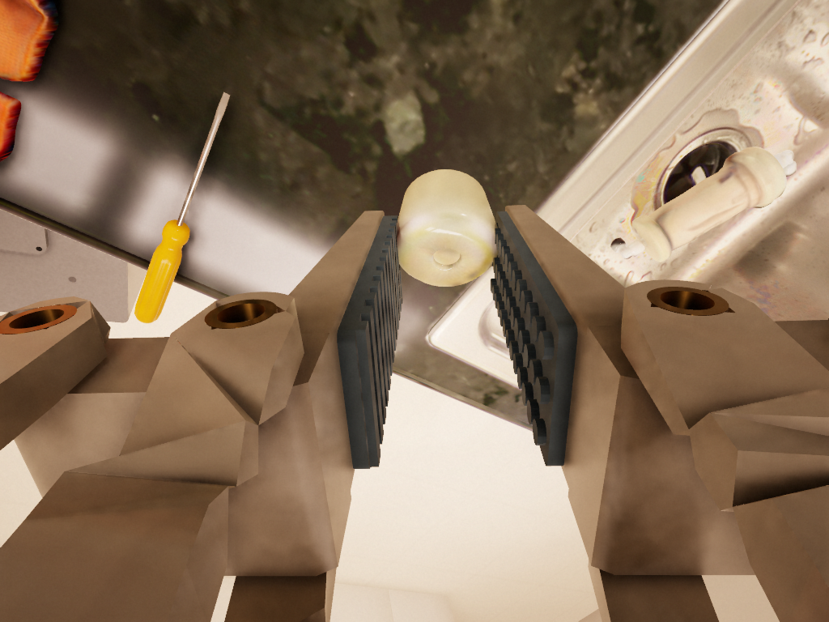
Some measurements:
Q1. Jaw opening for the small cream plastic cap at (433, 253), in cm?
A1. That'd be about 2.0 cm.

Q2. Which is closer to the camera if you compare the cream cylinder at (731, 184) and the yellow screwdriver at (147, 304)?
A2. The yellow screwdriver, it seems.

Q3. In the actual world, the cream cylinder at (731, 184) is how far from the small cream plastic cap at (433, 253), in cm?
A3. About 50.6 cm, straight-line.

